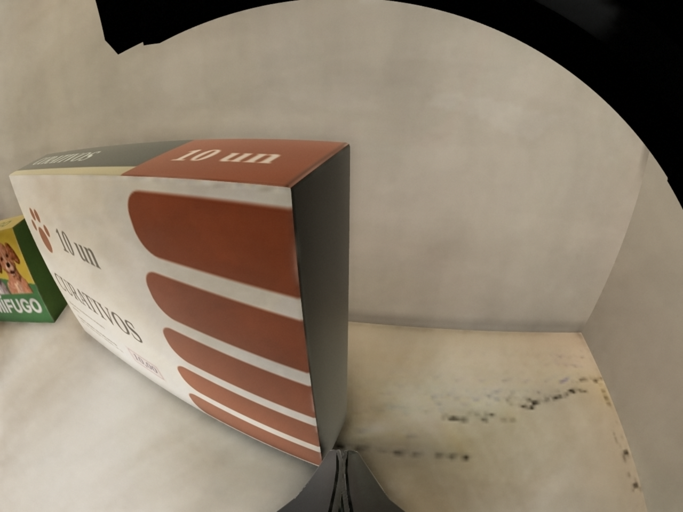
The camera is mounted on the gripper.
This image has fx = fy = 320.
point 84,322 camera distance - 12 centimetres
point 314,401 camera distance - 6 centimetres
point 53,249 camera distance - 9 centimetres
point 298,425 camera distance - 7 centimetres
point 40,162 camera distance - 8 centimetres
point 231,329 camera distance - 6 centimetres
